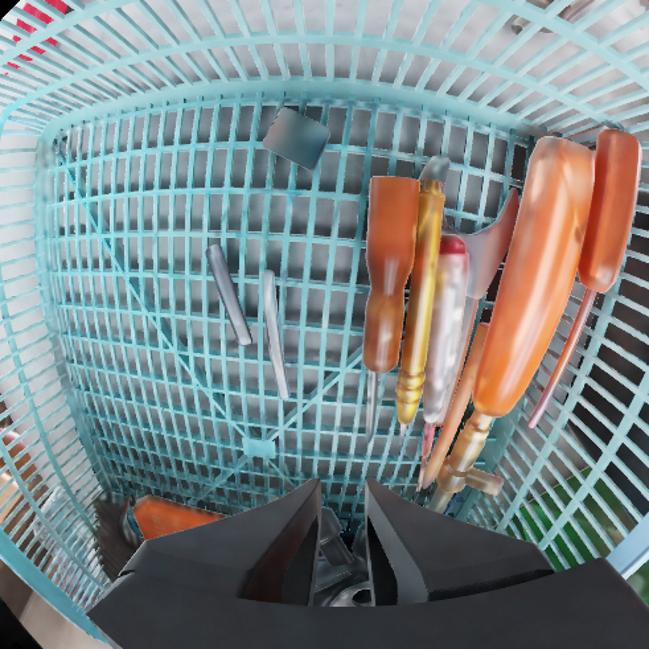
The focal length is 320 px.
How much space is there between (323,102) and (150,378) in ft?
0.490

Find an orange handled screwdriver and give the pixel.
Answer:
(385, 201)

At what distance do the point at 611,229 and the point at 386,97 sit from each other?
0.092 m

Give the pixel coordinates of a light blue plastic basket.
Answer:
(637, 553)

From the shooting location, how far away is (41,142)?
100mm

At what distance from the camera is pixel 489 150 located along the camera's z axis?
10.1 cm

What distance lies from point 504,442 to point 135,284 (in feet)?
0.657

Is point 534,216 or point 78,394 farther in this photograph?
point 78,394

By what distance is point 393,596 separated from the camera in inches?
2.54

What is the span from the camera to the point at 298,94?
0.335 ft

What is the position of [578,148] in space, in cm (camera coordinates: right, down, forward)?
(8.3, -6.1, 7.3)

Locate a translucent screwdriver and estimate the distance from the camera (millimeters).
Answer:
[436, 391], 129 millimeters

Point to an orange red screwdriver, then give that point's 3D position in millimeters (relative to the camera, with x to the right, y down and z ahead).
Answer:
(620, 146), at (93, -60, 61)

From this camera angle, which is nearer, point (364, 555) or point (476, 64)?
point (476, 64)

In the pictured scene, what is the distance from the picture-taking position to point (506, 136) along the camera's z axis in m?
0.098

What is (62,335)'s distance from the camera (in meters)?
0.145

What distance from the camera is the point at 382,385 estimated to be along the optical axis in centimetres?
14.2

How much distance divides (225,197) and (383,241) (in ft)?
0.209

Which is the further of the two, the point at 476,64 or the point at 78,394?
the point at 78,394

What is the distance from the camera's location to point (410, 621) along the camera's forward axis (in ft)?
0.078

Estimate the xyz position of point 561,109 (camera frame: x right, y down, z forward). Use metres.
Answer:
(0.078, -0.075, 0.071)
